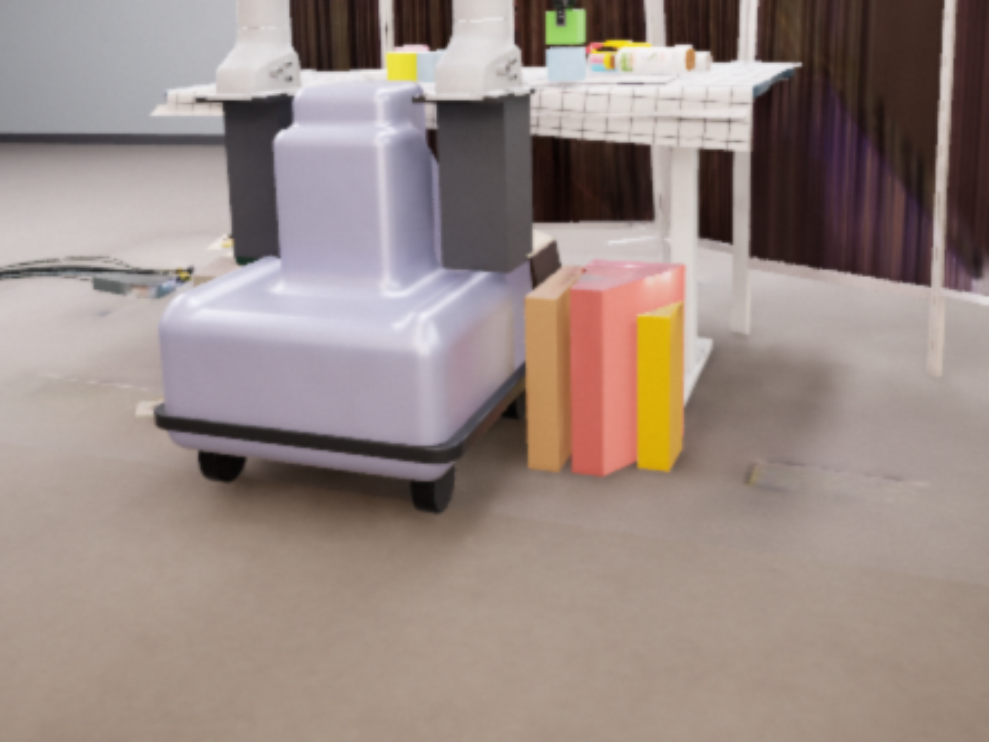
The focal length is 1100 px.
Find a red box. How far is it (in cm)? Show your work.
Pixel: (595, 433)
Opposite edges: (628, 261), (628, 462)
Apparent span = 462 - 261 = 201 px
Actual span ≈ 40.0 cm
Depth = focal length · actual span / apparent span = 1100 · 40.0 / 201 = 218.9 cm
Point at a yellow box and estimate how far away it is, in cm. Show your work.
Pixel: (667, 321)
Opposite edges: (660, 307), (660, 470)
Apparent span = 470 - 307 = 163 px
Actual span ≈ 31.9 cm
Depth = focal length · actual span / apparent span = 1100 · 31.9 / 163 = 215.3 cm
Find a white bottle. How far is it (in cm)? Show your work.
Pixel: (662, 56)
Opposite edges: (610, 59), (694, 59)
Apparent span = 694 - 610 = 84 px
Actual span ≈ 20.1 cm
Depth = focal length · actual span / apparent span = 1100 · 20.1 / 84 = 263.2 cm
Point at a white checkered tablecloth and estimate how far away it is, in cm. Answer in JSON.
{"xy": [562, 108], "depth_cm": 227.3}
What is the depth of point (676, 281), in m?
2.217
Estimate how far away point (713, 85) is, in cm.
217.2
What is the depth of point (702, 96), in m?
2.168
